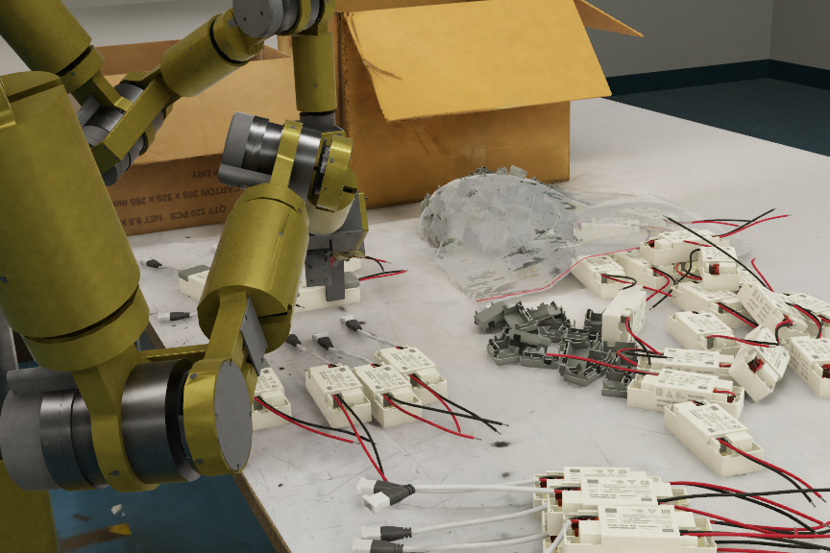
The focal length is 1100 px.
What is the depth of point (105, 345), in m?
0.631
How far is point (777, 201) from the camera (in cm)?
169.8
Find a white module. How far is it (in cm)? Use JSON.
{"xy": [732, 437], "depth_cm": 93.9}
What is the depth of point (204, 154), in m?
1.561
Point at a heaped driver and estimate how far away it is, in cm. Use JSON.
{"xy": [765, 300], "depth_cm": 118.4}
